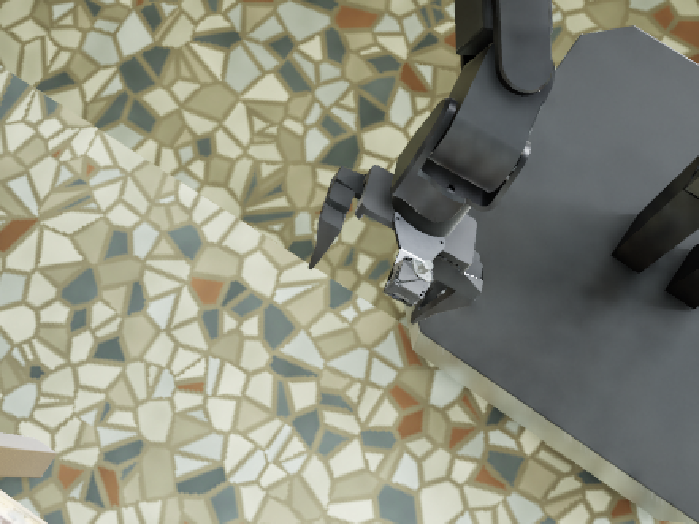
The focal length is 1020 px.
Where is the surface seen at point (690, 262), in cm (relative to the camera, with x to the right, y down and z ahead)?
(49.3, 0.0, 149.1)

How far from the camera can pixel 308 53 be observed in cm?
188.5

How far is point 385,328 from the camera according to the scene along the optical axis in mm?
1773

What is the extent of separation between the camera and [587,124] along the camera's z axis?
160.2cm

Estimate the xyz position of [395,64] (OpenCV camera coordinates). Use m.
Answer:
(0.085, -0.366, 1.879)

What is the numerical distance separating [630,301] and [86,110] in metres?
1.023

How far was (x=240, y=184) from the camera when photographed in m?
1.831

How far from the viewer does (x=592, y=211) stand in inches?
61.87

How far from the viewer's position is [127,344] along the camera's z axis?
5.807 feet

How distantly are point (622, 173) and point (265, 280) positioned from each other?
24.80 inches

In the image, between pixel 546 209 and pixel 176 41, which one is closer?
pixel 546 209

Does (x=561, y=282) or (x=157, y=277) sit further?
(x=157, y=277)

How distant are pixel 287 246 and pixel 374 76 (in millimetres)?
357

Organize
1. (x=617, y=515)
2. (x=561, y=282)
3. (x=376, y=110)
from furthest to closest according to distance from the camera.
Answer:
(x=376, y=110)
(x=617, y=515)
(x=561, y=282)

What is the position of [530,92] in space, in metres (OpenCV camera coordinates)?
(0.134, -0.126, 0.757)

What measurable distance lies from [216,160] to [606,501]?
89.7cm

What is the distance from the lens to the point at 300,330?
177.3cm

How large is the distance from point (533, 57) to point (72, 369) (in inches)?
48.30

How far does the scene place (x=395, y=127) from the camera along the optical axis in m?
1.853

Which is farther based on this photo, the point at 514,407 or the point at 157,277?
the point at 157,277

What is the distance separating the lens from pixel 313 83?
1.872 m

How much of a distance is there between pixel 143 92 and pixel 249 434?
66.0cm

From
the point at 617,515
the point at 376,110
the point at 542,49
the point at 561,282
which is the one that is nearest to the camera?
the point at 542,49
